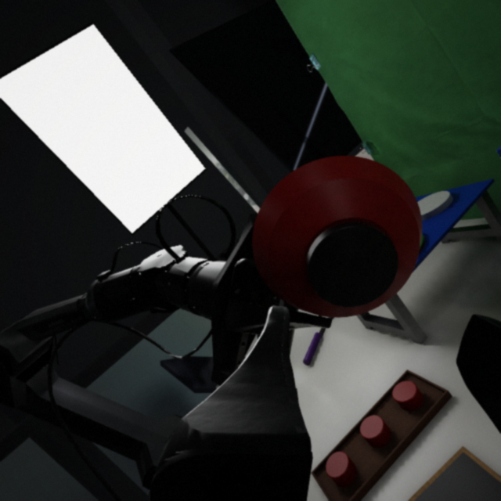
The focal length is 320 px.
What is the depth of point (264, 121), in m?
1.054
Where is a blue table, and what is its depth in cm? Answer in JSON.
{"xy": [437, 212], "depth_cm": 61.0}
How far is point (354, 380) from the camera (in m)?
0.575
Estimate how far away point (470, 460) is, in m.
0.346
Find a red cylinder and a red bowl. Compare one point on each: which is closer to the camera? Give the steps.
Red cylinder: pixel (377, 431), depth ~ 43.3 cm
Red bowl: pixel (366, 237), depth ~ 16.1 cm
Comparison: 16.1 < 43.3
Answer: red bowl
